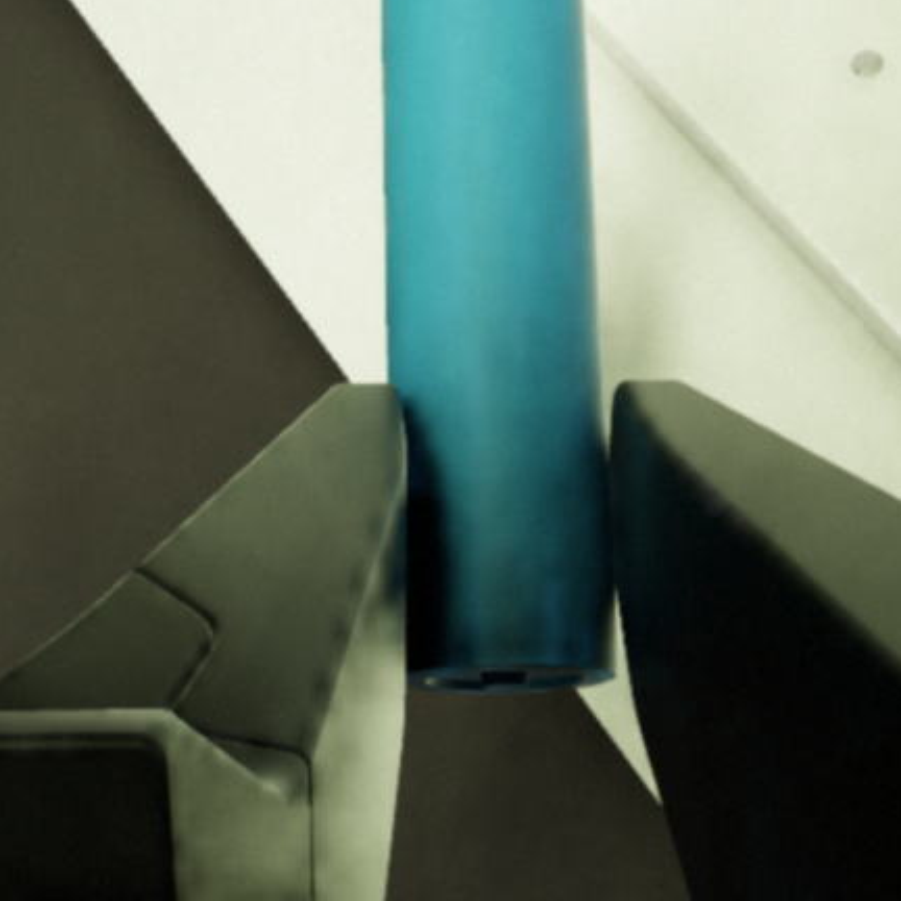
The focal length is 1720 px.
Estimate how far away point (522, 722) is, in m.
0.189
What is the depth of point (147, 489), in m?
0.214
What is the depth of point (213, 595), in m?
0.074
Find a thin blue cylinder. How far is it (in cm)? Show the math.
Position in the image: (478, 439)
Opposite edges: (385, 324), (600, 313)
Size in the image = √((600 − 385)² + (324 − 313)²) = 215 px
Actual size ≈ 1.4 cm
Depth = focal length × actual size ÷ size in the image = 1720 × 1.4 ÷ 215 = 11.2 cm
